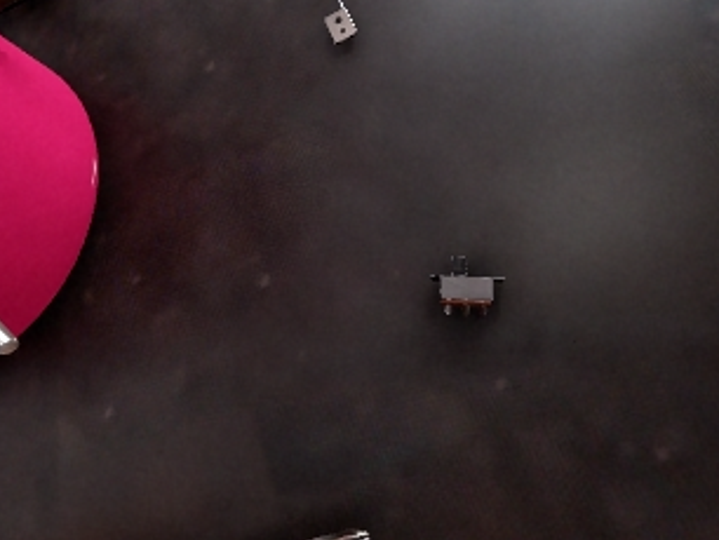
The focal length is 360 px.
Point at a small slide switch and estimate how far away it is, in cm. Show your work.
Location: (468, 294)
Edges: (440, 277), (490, 303)
Size in pixels = √((490 - 440)² + (303 - 277)²) = 56 px
True size ≈ 1.2 cm
Depth = focal length × true size / size in pixels = 360 × 1.2 / 56 = 7.7 cm
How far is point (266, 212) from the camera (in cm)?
9.7
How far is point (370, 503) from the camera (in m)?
0.080
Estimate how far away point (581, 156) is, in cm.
8.5
